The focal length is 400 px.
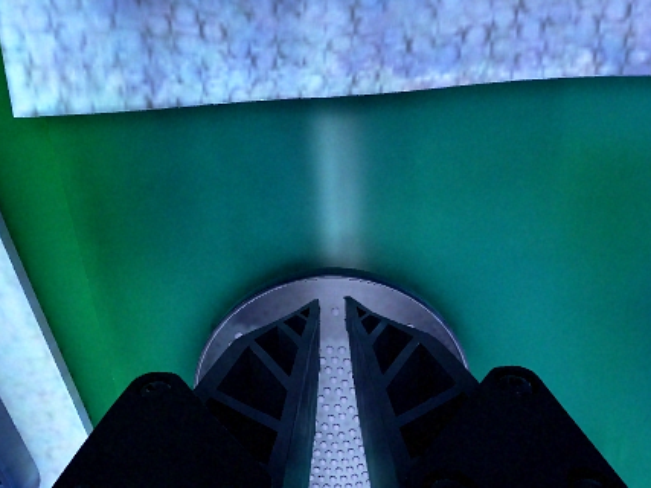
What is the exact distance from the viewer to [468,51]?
11.4 cm

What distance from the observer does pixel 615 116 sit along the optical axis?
124 millimetres

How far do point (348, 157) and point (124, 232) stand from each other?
0.08m

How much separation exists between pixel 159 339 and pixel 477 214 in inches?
4.75

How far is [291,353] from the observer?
86 mm

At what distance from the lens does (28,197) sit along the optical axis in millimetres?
135

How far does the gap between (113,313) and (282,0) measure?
0.12 m

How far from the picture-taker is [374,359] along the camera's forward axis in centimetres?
7.6

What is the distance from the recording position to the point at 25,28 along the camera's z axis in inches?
4.42

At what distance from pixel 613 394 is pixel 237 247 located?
0.497 feet

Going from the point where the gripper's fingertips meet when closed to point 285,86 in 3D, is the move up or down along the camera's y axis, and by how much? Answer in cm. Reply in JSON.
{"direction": "up", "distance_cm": 7.0}

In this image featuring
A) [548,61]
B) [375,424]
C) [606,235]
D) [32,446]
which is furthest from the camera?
[32,446]

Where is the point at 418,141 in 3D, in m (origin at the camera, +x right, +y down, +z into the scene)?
(0.029, -0.032, 0.126)

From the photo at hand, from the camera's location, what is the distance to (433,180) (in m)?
0.13

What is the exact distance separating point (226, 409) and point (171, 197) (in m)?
0.09

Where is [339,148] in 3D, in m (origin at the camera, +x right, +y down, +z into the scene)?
(0.004, -0.030, 0.127)

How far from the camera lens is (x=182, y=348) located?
148mm

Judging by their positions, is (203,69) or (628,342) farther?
(628,342)

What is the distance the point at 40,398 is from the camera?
0.15 meters

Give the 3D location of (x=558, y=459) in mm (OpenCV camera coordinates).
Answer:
(26, 24, 45)

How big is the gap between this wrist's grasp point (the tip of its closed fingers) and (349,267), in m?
0.02

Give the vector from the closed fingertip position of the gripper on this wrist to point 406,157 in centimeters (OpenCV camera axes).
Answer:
(2.3, -5.2, 0.3)

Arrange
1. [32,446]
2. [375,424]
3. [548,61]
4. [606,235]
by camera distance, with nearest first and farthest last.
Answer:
1. [375,424]
2. [548,61]
3. [606,235]
4. [32,446]

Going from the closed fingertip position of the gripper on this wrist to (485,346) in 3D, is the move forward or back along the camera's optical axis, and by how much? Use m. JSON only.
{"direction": "forward", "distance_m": 0.023}

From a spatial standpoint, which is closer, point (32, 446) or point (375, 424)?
point (375, 424)

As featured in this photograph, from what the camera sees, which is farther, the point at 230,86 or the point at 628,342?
the point at 628,342
